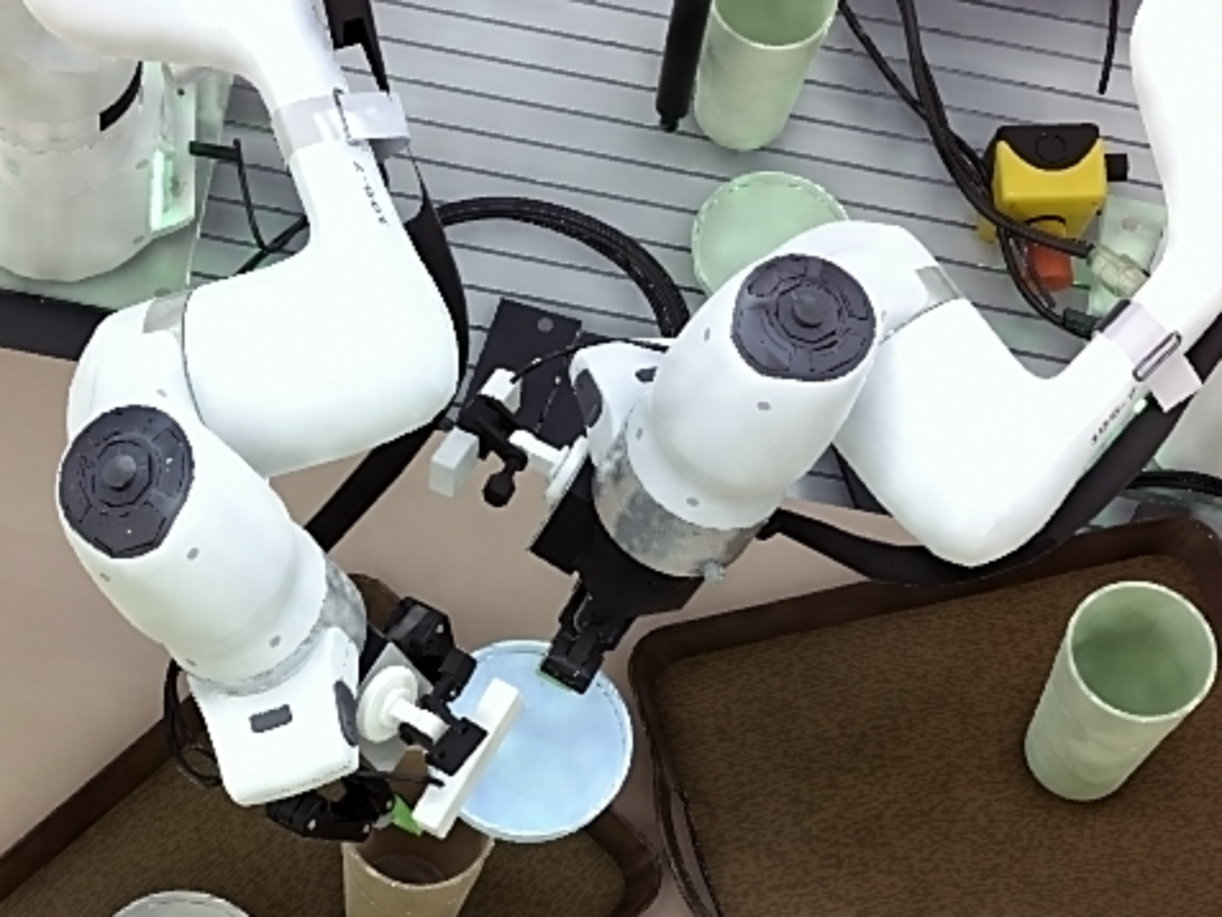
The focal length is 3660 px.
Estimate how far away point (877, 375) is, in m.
1.78
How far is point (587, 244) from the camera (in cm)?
255.4
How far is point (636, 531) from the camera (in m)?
1.83
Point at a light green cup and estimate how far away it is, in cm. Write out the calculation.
Position in the image: (1164, 651)
Opposite edges: (1063, 642), (1163, 738)
Span in pixels = √((1163 − 1063)² + (738 − 642)²) = 139 px
Actual span ≈ 8.4 cm
Distance = focal length × actual span ÷ span in pixels = 3660 × 8.4 ÷ 139 = 221.2 cm
